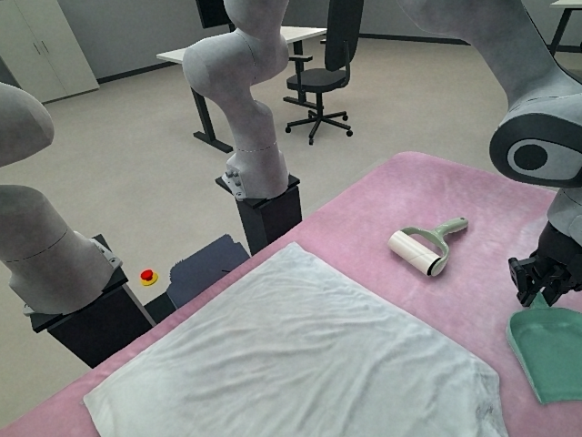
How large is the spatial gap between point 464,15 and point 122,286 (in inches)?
29.31

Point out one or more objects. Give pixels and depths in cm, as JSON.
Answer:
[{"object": "lint roller", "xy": [457, 226], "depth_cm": 62.7}, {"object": "green dustpan", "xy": [563, 347], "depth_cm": 44.2}, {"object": "cream cylindrical roll", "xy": [422, 258], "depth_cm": 56.2}]

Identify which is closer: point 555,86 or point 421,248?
point 555,86

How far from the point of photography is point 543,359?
433 mm

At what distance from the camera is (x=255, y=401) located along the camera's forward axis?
0.440 m

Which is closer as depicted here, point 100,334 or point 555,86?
point 555,86

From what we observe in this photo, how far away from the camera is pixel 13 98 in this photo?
450 mm

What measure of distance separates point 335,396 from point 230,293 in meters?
0.270

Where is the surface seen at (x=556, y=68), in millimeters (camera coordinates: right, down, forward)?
(350, -196, 375)

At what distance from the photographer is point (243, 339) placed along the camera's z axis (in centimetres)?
51.7

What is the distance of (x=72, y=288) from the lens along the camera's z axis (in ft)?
1.939

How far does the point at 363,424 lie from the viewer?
401 mm

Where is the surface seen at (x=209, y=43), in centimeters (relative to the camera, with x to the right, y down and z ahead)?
(-15.8, -34.2, 59.1)

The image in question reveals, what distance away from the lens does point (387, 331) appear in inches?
19.46

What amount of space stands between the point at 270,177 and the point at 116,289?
0.434 meters

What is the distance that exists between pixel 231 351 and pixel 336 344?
0.175m

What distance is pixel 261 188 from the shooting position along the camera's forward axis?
0.811 metres

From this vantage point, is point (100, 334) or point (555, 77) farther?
point (100, 334)
